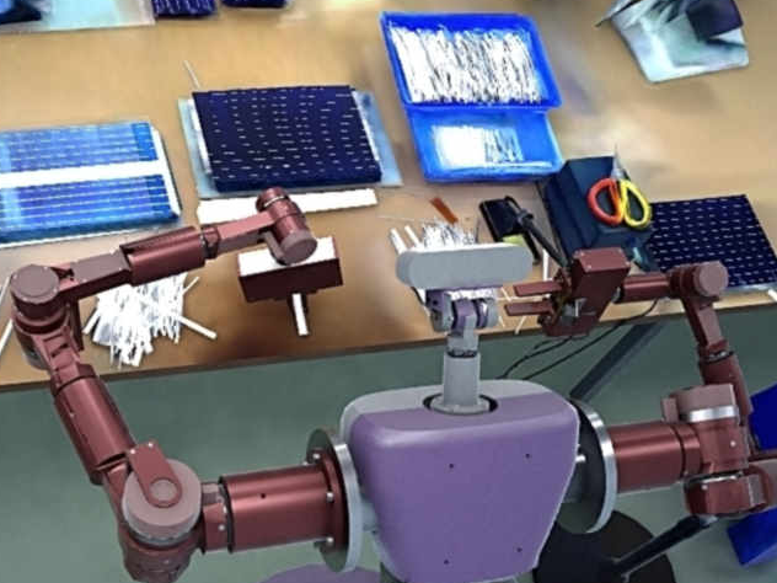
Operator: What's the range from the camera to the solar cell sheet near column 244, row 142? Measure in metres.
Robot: 1.8
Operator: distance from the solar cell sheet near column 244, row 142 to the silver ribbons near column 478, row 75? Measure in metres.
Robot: 0.5
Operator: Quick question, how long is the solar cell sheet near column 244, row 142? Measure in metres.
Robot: 0.3
